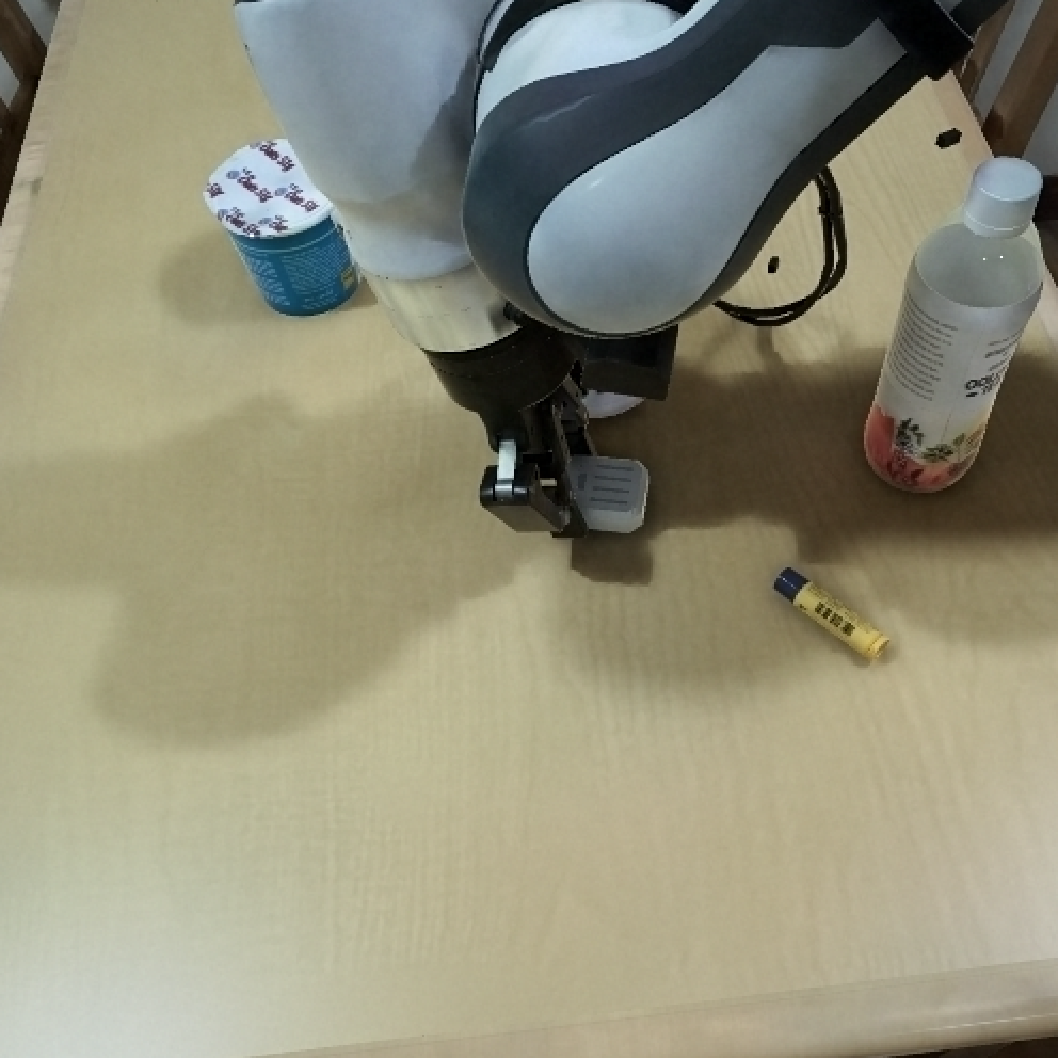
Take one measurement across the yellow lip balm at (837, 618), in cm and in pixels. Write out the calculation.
Physical size ≈ 5.4 cm
Edge pixels: (800, 591), (882, 651)
Apparent size = √((882 - 800)² + (651 - 591)²) = 102 px
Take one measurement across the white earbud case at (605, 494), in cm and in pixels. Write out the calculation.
Physical size ≈ 4.4 cm
Edge pixels: (602, 531), (609, 458)
Apparent size = √((609 - 602)² + (531 - 458)²) = 73 px
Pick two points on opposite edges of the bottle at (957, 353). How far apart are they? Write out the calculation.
Physical size ≈ 6.1 cm
Edge pixels: (892, 336), (1006, 366)
Apparent size = √((1006 - 892)² + (366 - 336)²) = 118 px
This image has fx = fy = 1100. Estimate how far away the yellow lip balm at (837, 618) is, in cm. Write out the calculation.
Distance from the camera = focal length × physical size / apparent size = 1100 × 5.4 / 102 = 58.2 cm
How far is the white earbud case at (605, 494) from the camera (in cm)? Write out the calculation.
Distance from the camera = focal length × physical size / apparent size = 1100 × 4.4 / 73 = 66.3 cm
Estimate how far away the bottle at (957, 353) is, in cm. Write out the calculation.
Distance from the camera = focal length × physical size / apparent size = 1100 × 6.1 / 118 = 56.9 cm
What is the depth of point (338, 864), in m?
0.557
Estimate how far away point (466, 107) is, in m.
0.420
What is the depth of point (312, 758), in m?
0.589
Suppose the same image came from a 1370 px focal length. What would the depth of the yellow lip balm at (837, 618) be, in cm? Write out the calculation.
Distance from the camera = focal length × physical size / apparent size = 1370 × 5.4 / 102 = 72.5 cm
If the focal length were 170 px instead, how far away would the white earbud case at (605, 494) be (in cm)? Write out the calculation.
Distance from the camera = focal length × physical size / apparent size = 170 × 4.4 / 73 = 10.2 cm
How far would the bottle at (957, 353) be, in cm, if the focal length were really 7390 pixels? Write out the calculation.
Distance from the camera = focal length × physical size / apparent size = 7390 × 6.1 / 118 = 382.0 cm
